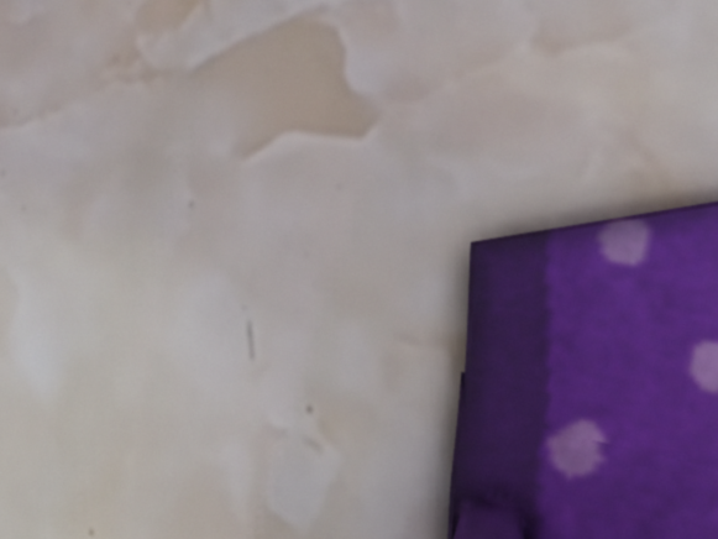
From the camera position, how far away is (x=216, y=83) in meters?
0.131

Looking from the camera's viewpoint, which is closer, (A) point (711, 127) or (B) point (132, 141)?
(A) point (711, 127)

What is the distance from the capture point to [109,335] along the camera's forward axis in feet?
0.431

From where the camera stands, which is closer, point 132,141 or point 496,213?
point 496,213

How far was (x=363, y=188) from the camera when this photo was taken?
11.7cm

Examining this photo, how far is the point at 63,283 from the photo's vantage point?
137mm

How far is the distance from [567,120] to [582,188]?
1.3 centimetres

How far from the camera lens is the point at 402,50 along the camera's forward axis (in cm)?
11.8

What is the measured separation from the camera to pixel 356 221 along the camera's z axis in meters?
0.116

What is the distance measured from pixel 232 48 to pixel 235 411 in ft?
0.250

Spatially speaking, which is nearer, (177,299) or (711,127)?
(711,127)

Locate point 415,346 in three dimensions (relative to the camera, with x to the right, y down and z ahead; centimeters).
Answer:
(1.1, 1.5, 10.9)

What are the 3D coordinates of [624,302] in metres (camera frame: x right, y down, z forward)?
(0.046, 0.006, 0.093)

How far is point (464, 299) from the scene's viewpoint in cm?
10.8

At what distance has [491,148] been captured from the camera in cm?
10.9

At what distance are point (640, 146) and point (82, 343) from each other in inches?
4.75

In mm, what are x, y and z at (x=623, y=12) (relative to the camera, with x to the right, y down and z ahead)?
(50, -49, 104)

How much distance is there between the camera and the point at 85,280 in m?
0.135

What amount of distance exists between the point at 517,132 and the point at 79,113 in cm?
9.8

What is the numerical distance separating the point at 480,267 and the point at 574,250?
0.017 m

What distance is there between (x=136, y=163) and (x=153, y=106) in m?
0.013
